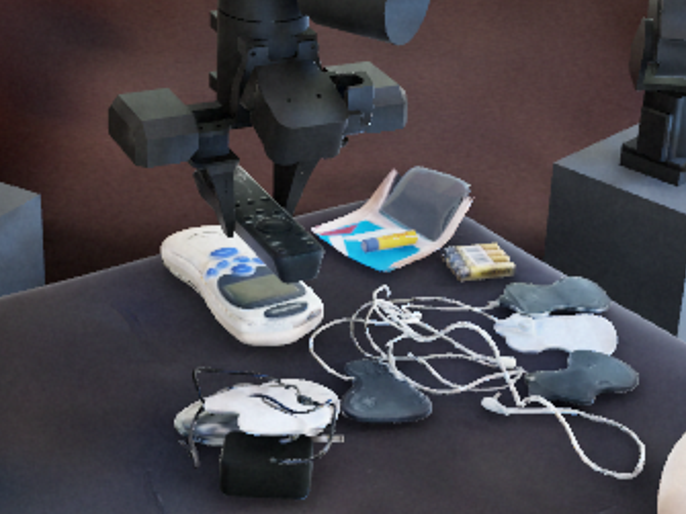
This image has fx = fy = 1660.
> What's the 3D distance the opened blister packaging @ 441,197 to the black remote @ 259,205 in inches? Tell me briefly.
roughly 7.7 in
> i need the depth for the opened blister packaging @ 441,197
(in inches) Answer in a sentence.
I'd estimate 49.0 in.
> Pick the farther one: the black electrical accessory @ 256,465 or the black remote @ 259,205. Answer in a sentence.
It's the black remote.
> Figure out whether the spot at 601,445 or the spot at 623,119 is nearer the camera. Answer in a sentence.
The nearer one is the spot at 601,445.
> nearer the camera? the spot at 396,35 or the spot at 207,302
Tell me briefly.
Going with the spot at 396,35.
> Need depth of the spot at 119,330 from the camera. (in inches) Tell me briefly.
Roughly 43.9 in from the viewpoint.
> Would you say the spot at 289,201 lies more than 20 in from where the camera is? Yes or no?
yes
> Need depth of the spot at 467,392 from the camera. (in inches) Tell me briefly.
Around 41.8 in.
